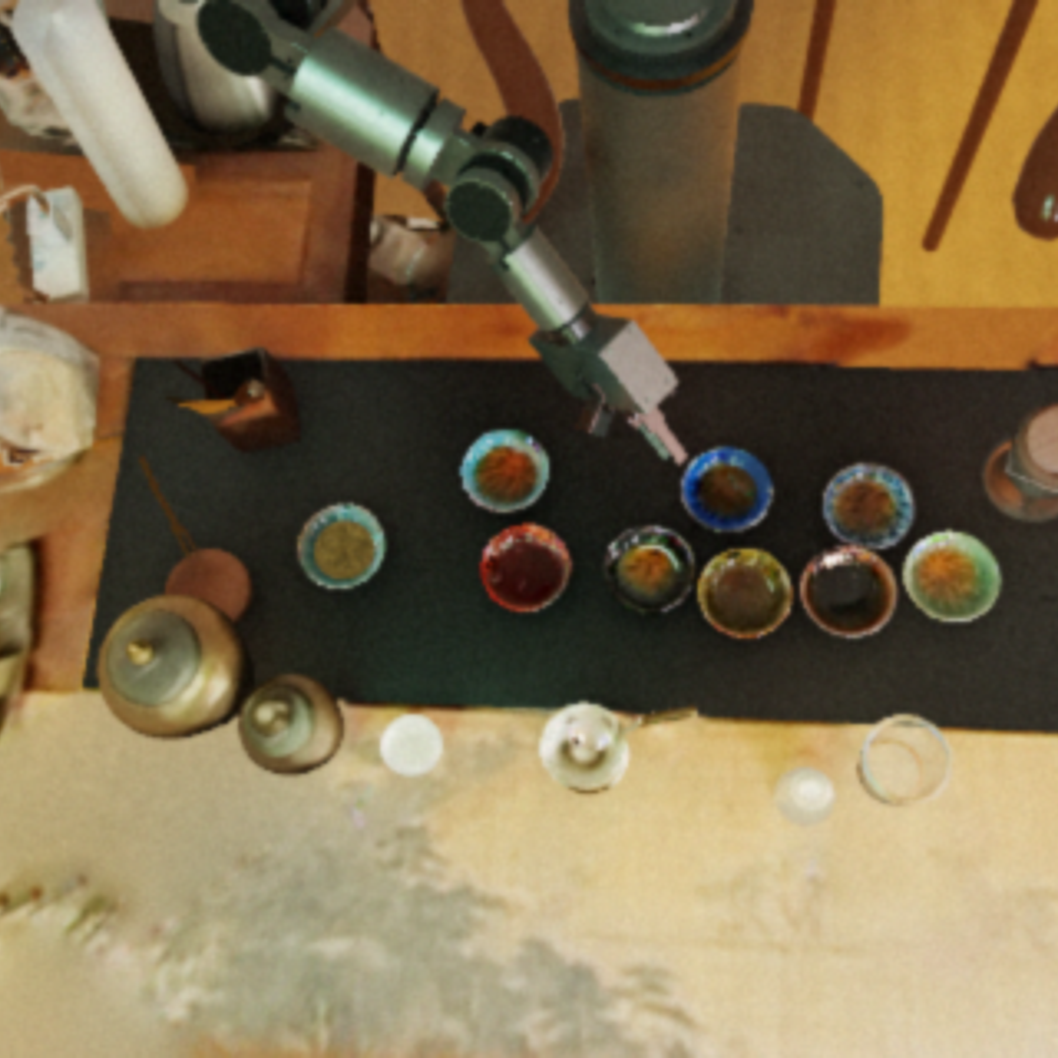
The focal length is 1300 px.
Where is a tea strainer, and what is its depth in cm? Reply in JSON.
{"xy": [593, 745], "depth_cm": 117.4}
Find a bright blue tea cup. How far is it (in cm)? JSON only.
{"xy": [735, 490], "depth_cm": 124.2}
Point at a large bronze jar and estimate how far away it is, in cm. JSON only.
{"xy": [229, 652], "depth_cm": 114.1}
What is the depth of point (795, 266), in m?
1.714
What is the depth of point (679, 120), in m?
1.209
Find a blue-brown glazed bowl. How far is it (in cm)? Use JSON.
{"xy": [854, 497], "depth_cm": 122.7}
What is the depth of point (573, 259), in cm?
175.3
